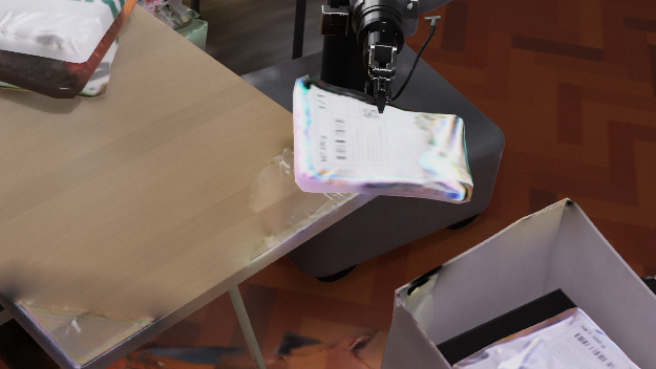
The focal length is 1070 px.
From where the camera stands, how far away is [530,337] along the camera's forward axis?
1701 millimetres

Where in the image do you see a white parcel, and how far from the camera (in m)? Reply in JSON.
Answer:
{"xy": [336, 134], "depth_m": 1.387}

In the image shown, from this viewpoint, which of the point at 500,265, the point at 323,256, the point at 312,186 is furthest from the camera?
the point at 323,256

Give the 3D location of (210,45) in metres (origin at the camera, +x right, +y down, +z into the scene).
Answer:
(-0.313, -0.370, 2.835)

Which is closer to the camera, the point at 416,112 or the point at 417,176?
the point at 417,176

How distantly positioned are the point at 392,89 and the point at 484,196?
318 mm

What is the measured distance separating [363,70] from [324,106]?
0.759m

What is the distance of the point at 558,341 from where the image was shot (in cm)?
169.9

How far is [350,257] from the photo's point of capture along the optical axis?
7.333 ft

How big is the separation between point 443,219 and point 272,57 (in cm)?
73.9

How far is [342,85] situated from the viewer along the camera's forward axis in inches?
86.43

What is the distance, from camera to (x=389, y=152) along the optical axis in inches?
54.02

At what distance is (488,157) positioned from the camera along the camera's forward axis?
229.4 cm

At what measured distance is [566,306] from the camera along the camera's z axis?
183.5cm

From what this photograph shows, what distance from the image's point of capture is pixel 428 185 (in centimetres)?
134.9

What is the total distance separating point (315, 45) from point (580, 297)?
1.246m

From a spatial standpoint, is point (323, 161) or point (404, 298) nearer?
point (323, 161)

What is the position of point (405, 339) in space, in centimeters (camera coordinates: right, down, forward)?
(12.1, 24.0, 165.4)
